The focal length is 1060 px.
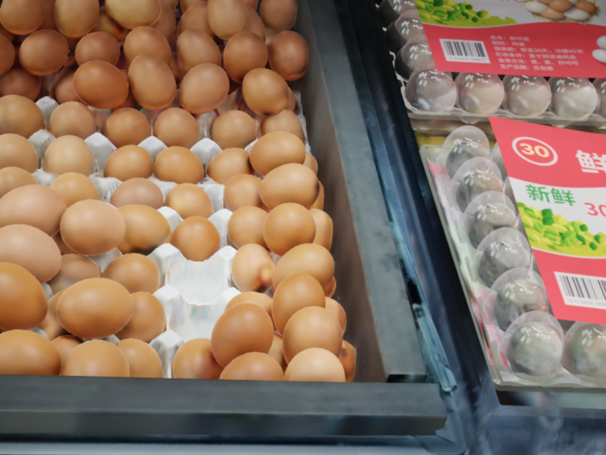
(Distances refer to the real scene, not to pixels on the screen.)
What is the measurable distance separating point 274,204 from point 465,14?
293 millimetres

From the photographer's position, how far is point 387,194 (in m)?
0.856

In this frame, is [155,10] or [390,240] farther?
[155,10]

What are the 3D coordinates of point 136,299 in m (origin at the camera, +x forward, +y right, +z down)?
(0.788, -0.124, 0.054)

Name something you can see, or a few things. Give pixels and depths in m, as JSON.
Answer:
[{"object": "brown egg", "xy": [74, 311], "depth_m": 0.734}]

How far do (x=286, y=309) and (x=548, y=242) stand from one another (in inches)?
8.10

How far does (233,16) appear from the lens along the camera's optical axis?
101.6cm

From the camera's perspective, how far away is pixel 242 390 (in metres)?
0.666

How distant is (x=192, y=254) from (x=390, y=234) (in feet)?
0.555

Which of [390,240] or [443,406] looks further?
[390,240]

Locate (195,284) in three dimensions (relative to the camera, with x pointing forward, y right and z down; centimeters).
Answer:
(87.4, -8.9, 4.7)

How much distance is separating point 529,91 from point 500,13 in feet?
0.347

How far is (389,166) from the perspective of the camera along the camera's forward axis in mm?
884

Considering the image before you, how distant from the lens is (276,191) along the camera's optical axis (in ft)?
2.873

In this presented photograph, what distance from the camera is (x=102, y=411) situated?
0.638 metres

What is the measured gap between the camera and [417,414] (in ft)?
2.219

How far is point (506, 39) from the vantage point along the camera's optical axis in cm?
99.9

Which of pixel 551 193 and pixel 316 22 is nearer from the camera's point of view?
pixel 551 193
